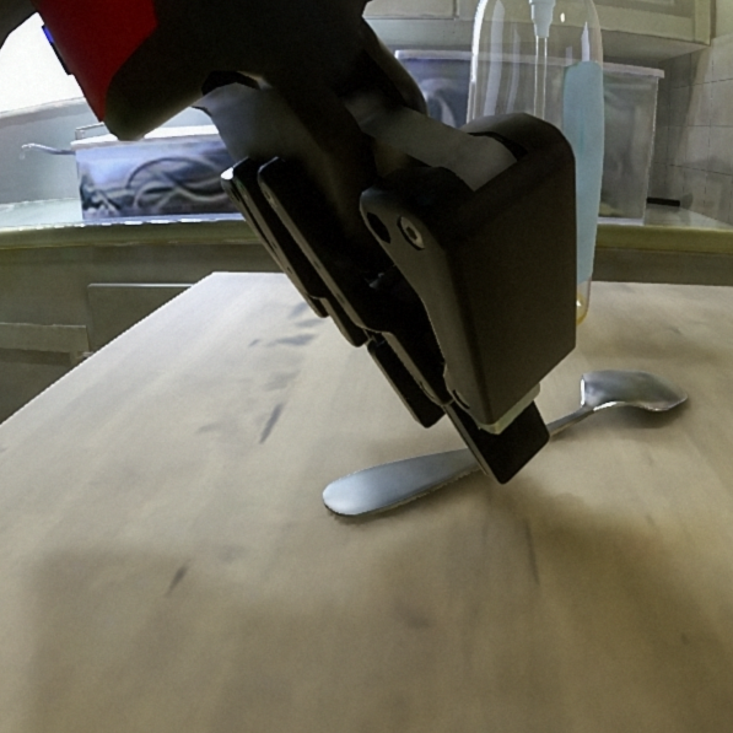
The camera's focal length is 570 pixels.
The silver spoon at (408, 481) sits 17.4 centimetres from the camera.
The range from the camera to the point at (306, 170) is 10.3 centimetres.
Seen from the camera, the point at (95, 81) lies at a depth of 8.7 centimetres.
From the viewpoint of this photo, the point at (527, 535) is 15.1 centimetres away.
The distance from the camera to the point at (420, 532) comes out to 15.6 centimetres.
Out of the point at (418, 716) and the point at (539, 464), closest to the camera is the point at (418, 716).
